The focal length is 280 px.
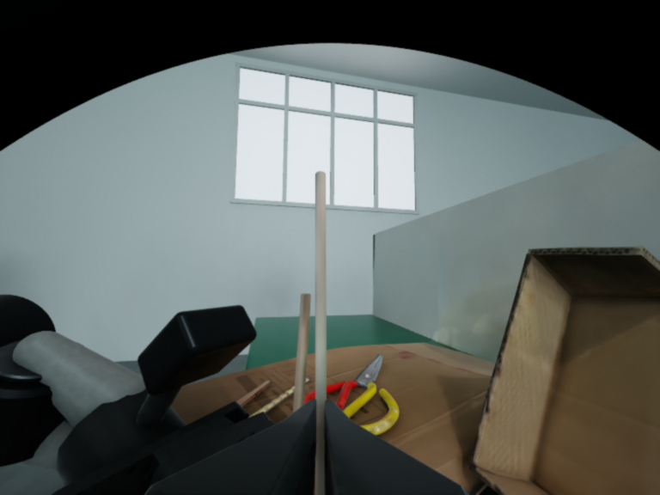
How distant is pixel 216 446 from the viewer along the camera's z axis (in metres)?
0.157

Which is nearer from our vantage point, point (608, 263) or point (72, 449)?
point (72, 449)

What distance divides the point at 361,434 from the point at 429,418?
31.6 centimetres

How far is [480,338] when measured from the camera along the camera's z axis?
2.335ft

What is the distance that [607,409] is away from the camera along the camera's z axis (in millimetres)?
251

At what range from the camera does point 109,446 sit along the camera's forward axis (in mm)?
146

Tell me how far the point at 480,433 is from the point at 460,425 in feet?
0.219

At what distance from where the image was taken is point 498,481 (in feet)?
0.761

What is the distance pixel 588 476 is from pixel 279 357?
584 mm

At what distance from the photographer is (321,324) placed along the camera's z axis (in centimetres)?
10.9

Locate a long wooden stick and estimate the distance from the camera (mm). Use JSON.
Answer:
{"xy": [301, 364], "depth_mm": 128}

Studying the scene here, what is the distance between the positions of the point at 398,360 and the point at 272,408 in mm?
257

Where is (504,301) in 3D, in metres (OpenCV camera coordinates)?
(0.407, 0.126, 0.649)

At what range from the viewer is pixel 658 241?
398 mm

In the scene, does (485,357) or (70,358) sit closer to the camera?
(70,358)

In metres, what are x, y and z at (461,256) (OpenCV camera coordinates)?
(0.379, 0.026, 0.797)

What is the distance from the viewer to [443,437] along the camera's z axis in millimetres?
287

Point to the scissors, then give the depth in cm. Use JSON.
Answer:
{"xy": [369, 370], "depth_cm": 43.5}

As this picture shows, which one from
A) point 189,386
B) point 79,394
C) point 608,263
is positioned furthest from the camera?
point 189,386
